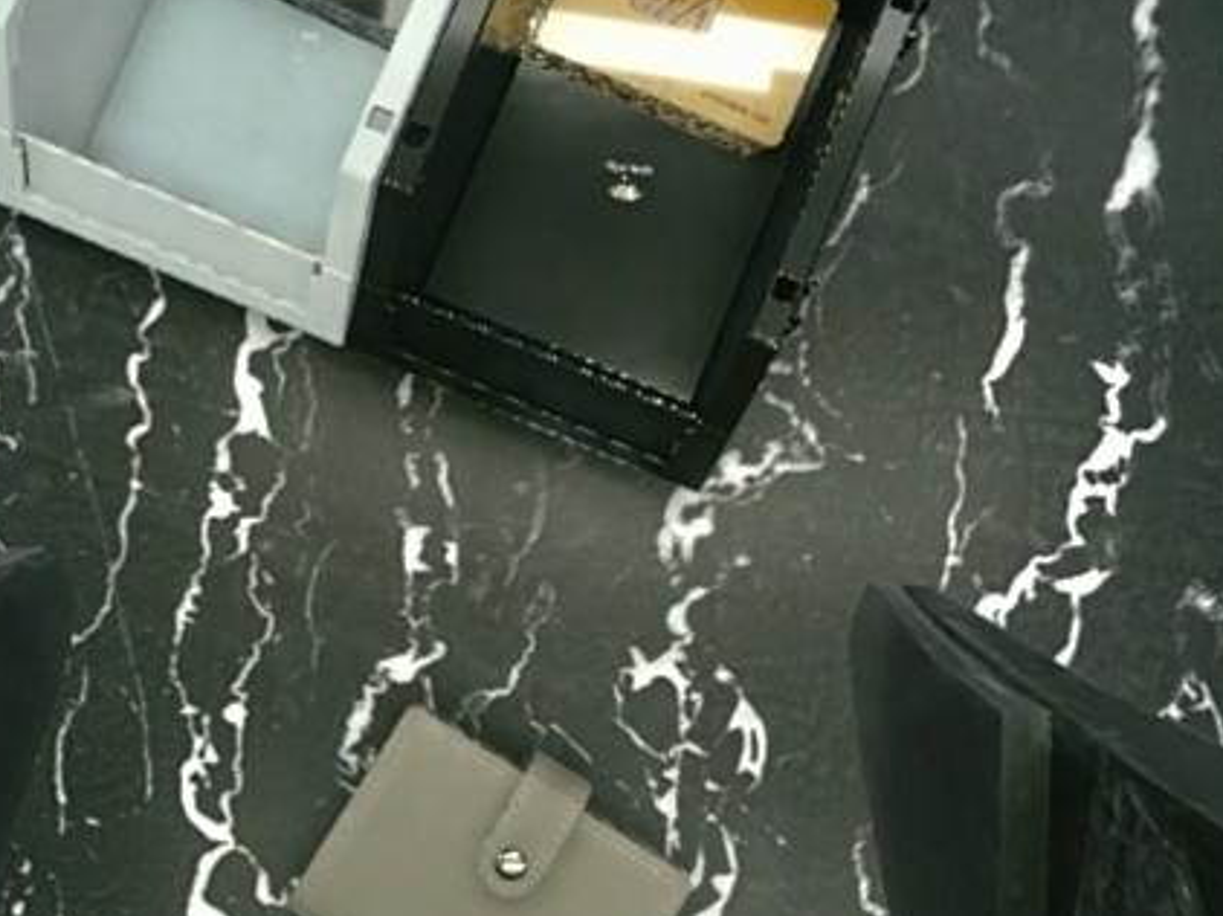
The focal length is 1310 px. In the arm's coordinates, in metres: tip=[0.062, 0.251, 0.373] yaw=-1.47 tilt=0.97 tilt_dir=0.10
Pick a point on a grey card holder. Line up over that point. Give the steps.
Grey card holder: at (447, 810)
Where the gripper would land: (515, 555)
Gap right in the picture ≈ -0.017 m
Gap up in the picture ≈ -0.080 m
Picture right, in the arm's axes = (cos(yaw), sin(yaw)) = (cos(-1.47), sin(-1.47)) = (0.101, -0.995)
Picture up, in the arm's axes = (-sin(yaw), cos(yaw)) = (0.995, 0.101)
Move = gap right × picture right + gap up × picture up = -0.017 × (0.101, -0.995) + (-0.080) × (0.995, 0.101) = (-0.081, 0.009) m
New position = tip + move = (0.062, 0.251) + (-0.081, 0.009) = (-0.019, 0.260) m
Distance to move = √((-0.081)² + 0.009²) = 0.081 m
Lined up already (within 0.02 m)? 0.081 ≥ 0.02, so no
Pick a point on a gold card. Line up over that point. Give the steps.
Gold card: at (749, 30)
Where the gripper would land: (515, 555)
Gap right in the picture ≈ 0.069 m
Gap up in the picture ≈ 0.174 m
Picture right, in the arm's axes = (cos(yaw), sin(yaw)) = (cos(-1.47), sin(-1.47)) = (0.101, -0.995)
Picture up, in the arm's axes = (-sin(yaw), cos(yaw)) = (0.995, 0.101)
Move = gap right × picture right + gap up × picture up = 0.069 × (0.101, -0.995) + 0.174 × (0.995, 0.101) = (0.180, -0.051) m
New position = tip + move = (0.062, 0.251) + (0.180, -0.051) = (0.242, 0.200) m
Distance to move = √(0.180² + (-0.051)²) = 0.187 m
Lined up already (within 0.02 m)? 0.187 ≥ 0.02, so no
